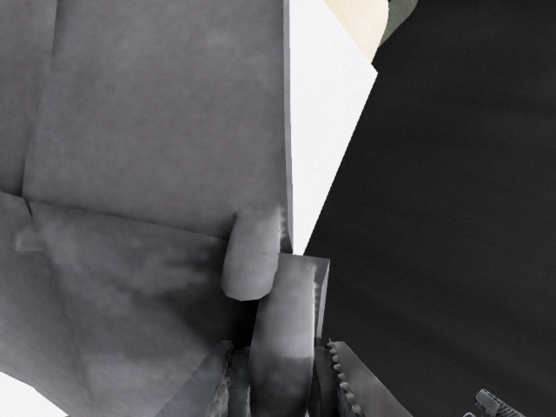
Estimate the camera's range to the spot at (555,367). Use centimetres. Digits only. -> 97.9
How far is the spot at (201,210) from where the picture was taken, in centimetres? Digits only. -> 9.4
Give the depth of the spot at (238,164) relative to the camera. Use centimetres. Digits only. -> 9.3
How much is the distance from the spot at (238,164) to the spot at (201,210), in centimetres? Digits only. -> 1.4
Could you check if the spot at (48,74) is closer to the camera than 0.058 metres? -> No
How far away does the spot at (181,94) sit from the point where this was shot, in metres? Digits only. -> 0.101
